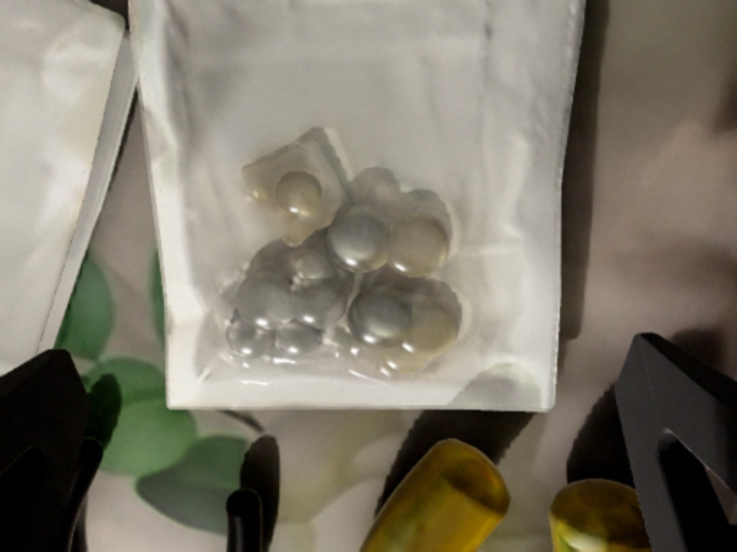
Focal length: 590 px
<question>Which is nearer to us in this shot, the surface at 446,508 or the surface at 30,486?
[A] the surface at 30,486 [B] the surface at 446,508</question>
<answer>[A]</answer>
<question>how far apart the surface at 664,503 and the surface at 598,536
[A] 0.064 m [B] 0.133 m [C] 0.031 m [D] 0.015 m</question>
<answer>[C]</answer>
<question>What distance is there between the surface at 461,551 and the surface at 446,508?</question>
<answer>0.009 m</answer>
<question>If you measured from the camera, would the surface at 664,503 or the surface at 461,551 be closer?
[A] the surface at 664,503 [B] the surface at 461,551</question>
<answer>[A]</answer>
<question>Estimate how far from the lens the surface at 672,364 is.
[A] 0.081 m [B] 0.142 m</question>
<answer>[A]</answer>
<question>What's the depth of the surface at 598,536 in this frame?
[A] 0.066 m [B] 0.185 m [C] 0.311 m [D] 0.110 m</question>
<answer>[D]</answer>
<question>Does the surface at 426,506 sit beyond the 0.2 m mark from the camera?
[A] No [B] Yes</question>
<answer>[A]</answer>
